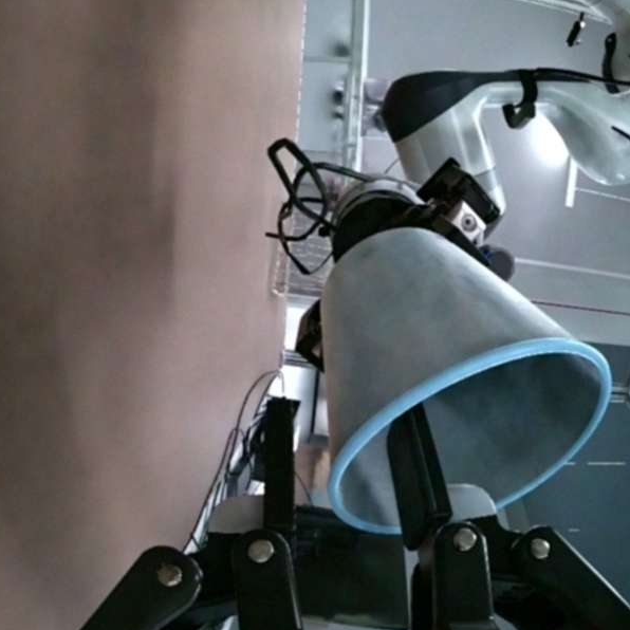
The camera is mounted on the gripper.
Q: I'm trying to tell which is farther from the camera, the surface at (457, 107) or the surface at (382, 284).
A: The surface at (457, 107)
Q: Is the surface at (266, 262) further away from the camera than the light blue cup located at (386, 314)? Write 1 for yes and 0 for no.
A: 1
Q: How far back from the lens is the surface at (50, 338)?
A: 29.4 centimetres
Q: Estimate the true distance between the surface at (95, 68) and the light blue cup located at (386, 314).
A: 33.5 centimetres
